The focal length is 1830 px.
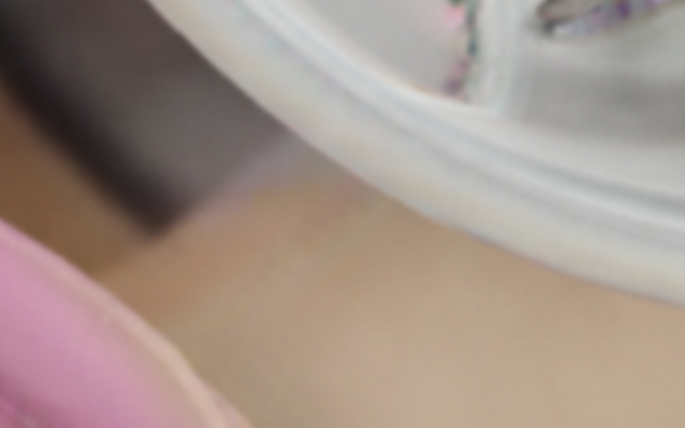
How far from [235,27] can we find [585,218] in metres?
0.023

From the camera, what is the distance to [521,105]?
0.176 meters

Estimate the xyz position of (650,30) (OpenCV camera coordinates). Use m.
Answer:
(0.030, -0.018, 0.176)

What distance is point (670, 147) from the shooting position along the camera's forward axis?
0.167m

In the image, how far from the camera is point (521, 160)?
0.118 metres

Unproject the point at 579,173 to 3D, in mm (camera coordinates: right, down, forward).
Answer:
(15, -3, 119)

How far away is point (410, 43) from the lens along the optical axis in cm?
17.7

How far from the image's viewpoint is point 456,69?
0.581 ft

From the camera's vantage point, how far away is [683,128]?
17.4 cm

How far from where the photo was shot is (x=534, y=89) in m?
0.177

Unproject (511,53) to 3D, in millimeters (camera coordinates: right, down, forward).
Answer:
(16, -16, 177)

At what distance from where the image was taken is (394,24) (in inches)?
7.01

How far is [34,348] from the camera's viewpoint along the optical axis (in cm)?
10.5
